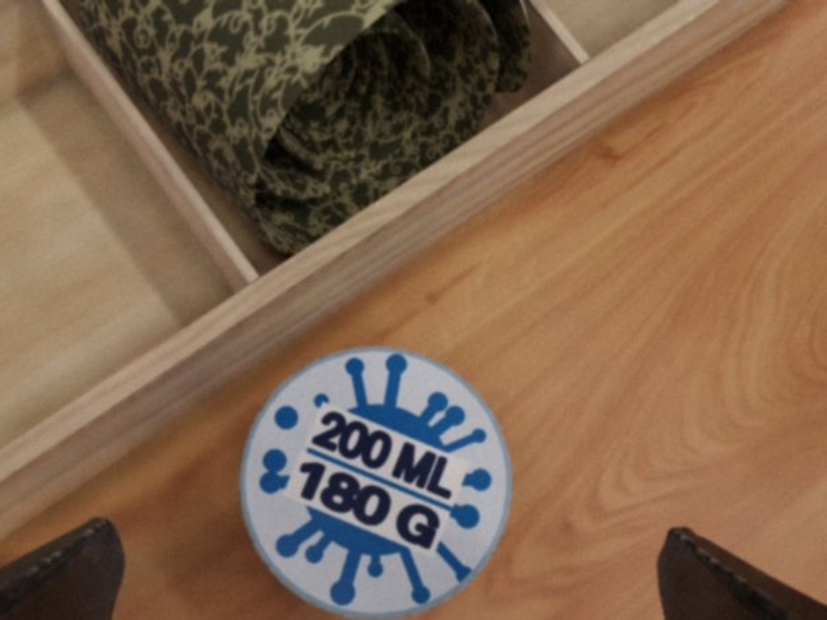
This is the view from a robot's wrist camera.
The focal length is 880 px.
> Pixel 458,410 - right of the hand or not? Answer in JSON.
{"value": true}
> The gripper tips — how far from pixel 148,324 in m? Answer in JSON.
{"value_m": 0.147}
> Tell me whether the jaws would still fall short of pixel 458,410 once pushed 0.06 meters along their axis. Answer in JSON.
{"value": false}
